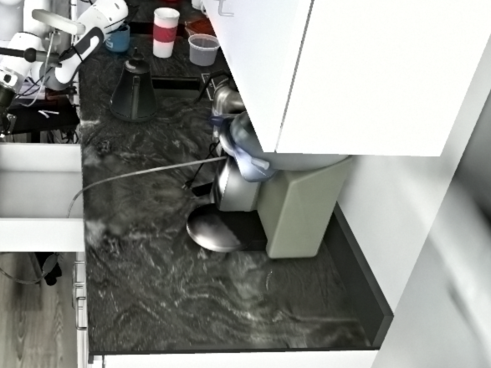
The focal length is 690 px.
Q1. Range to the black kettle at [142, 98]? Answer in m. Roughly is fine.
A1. 2.1 meters

